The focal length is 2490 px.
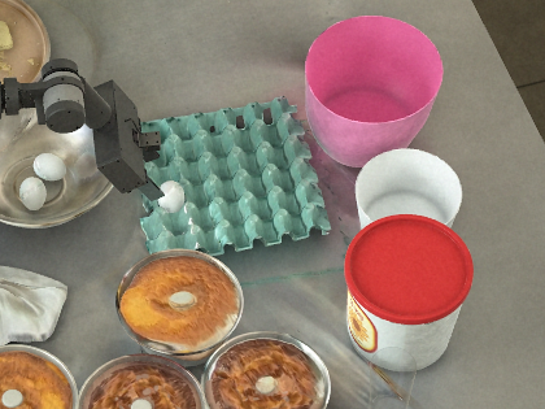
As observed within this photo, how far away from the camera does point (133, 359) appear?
12.521 feet

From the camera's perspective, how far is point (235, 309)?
3874mm

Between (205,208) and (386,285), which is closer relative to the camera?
(386,285)

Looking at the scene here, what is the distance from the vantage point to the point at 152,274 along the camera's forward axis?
3.901 metres

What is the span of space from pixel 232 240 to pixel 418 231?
1.112 ft

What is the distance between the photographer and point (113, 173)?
3.841m

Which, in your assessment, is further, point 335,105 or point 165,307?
point 335,105

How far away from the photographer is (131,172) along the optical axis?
384.4 centimetres

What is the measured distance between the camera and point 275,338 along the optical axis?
3.849m

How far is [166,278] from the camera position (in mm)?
3895

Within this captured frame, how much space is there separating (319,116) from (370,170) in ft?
0.396

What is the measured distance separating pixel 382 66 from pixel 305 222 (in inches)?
13.10

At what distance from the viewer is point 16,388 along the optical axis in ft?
12.378

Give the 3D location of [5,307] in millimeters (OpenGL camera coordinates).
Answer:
(-419, -161, -3907)

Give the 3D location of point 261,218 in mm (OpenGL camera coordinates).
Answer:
(-18, -23, -4065)

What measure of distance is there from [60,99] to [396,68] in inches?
28.43
